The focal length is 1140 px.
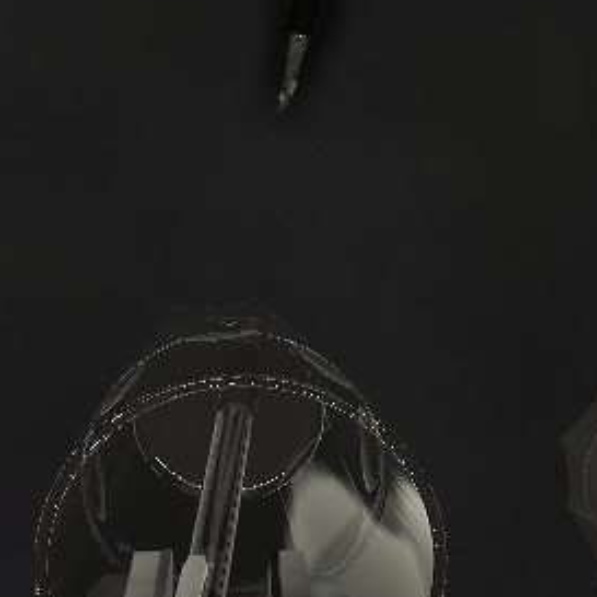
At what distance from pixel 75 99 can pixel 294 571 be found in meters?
0.160

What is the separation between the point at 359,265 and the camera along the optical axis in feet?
1.059

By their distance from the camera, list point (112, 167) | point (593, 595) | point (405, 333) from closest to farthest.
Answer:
point (112, 167) → point (405, 333) → point (593, 595)

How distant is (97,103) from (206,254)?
0.050 m

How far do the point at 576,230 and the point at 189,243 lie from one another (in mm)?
108

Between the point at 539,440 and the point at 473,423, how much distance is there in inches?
0.83

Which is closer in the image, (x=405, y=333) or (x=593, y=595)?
(x=405, y=333)

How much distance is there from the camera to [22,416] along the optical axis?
12.81 inches

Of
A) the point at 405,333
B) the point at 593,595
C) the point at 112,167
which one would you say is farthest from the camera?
the point at 593,595

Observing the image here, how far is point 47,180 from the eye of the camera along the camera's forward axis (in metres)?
0.309

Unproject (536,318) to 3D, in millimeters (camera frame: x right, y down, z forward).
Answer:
(68, 6, 332)

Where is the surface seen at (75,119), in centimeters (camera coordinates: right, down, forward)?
(-5.9, -4.7, 30.5)

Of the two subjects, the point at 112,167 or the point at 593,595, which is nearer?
the point at 112,167

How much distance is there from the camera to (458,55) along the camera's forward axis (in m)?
0.310

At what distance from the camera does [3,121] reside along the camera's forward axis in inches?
11.95

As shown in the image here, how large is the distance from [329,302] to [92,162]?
7.6cm

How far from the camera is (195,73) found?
0.305 meters

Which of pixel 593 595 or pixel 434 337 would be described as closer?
pixel 434 337

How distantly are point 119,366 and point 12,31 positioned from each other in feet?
0.311

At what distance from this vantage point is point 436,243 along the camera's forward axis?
1.060 ft

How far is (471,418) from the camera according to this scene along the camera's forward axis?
1.110 feet

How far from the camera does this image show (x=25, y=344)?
0.320 m

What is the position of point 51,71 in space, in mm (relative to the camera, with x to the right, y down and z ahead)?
(-65, -59, 301)
